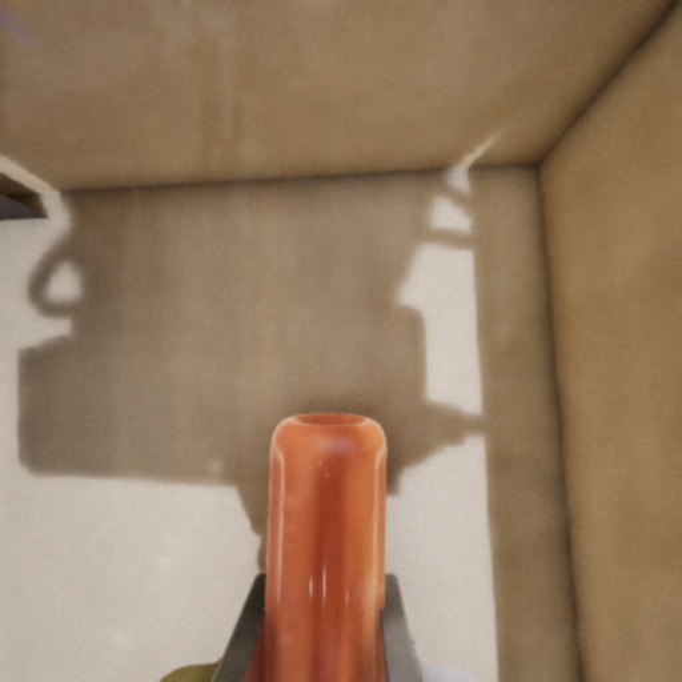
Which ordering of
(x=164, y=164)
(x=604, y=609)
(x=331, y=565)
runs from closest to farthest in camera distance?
(x=331, y=565)
(x=604, y=609)
(x=164, y=164)

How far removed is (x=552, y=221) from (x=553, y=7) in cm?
6.4

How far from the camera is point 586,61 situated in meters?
0.085

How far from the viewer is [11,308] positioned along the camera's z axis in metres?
0.136

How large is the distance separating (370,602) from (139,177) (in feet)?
0.544

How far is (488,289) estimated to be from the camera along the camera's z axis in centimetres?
12.3

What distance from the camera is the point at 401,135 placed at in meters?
0.110

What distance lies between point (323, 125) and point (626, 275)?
10.1 cm

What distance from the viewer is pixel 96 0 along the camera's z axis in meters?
0.069

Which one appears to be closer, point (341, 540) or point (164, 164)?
point (341, 540)

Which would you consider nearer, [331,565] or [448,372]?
[331,565]

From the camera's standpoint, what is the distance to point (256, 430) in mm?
124

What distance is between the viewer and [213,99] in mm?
94

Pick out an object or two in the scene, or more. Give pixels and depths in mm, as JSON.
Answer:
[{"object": "screwdriver", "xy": [332, 552], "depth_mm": 70}]

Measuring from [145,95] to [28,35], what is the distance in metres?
0.024

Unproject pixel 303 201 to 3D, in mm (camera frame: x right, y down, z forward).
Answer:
(-16, -58, 132)

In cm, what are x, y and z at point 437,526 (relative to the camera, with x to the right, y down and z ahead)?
(3.5, 6.8, 11.7)

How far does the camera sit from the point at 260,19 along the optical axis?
0.240 ft
